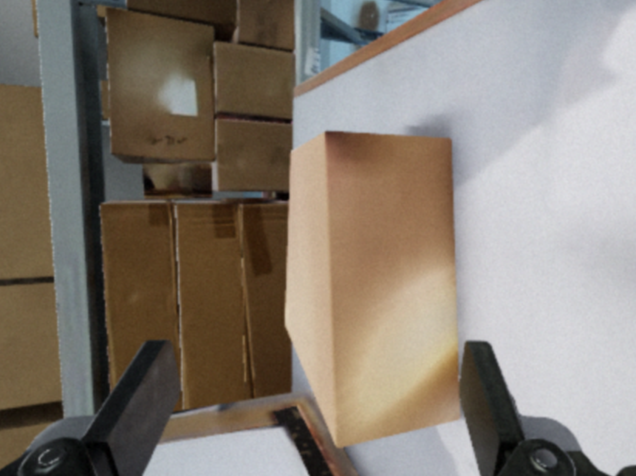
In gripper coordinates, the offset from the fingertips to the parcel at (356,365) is 0.01 meters to the right, 0.08 meters down and 0.08 meters forward.
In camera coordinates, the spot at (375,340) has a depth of 0.26 meters.
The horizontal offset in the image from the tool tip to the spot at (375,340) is 0.02 meters to the right.
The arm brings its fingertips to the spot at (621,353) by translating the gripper 0.12 meters to the right, 0.03 meters down and 0.02 meters forward.
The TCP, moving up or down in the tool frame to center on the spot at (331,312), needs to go 0.05 meters down.
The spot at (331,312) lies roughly 0.10 meters from the fingertips.
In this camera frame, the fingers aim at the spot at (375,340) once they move down.
